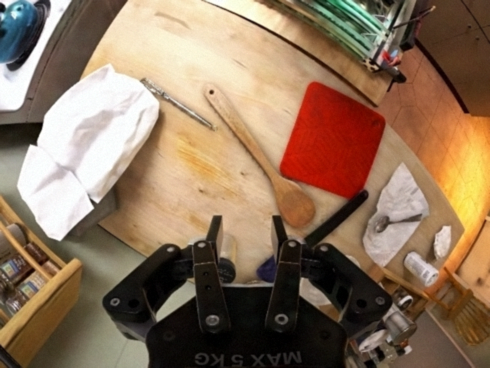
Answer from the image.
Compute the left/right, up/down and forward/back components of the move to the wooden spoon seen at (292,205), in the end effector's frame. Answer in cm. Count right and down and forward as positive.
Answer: 9.1, 8.7, 21.2
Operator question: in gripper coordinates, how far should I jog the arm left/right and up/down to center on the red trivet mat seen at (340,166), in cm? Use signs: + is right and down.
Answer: 18.3, 1.2
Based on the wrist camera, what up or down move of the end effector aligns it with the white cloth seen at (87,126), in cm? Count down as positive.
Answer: -8.4
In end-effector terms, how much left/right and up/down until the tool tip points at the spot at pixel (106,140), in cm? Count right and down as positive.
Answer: -21.7, -5.6
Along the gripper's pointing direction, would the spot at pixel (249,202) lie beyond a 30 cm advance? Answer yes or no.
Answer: no
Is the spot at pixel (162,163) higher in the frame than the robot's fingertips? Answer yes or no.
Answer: yes
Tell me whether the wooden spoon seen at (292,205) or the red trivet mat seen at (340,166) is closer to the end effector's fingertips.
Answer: wooden spoon
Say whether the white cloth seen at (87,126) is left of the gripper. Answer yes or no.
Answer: yes
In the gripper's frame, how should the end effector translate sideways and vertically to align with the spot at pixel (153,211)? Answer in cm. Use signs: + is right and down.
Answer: -18.8, 10.4
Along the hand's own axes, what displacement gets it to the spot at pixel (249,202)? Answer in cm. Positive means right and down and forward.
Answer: 0.8, 8.2, 21.6
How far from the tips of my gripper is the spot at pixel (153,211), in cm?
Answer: 30.1
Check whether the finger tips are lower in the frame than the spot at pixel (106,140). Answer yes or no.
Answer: yes
